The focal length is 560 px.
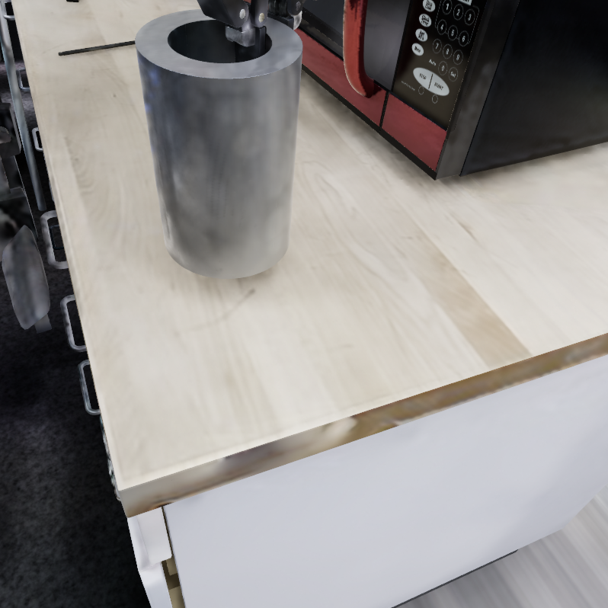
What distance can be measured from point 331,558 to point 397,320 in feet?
1.215

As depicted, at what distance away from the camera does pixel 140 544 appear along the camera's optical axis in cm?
50.1

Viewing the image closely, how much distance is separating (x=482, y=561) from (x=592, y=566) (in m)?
0.323

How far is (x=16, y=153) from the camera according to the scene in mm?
730

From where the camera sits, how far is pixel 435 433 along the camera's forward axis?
1.760 ft

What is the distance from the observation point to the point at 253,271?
42.9 cm

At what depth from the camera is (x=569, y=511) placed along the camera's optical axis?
1.063 m

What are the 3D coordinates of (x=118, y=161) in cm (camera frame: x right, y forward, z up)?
(-19.2, 58.9, 14.7)

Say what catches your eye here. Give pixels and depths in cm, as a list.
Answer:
- cylinder [241, 120]: 33.7 cm

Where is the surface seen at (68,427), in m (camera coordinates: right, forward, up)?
(-0.563, 1.337, -0.294)

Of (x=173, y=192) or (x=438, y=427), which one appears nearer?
(x=173, y=192)

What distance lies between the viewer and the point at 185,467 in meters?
0.350

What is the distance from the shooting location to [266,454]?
0.377 metres

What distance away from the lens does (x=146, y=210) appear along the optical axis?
53.3 cm

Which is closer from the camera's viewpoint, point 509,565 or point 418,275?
point 418,275

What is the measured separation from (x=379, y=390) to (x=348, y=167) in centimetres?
30.1

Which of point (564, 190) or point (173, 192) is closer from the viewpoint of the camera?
point (173, 192)

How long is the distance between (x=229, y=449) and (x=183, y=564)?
219 millimetres
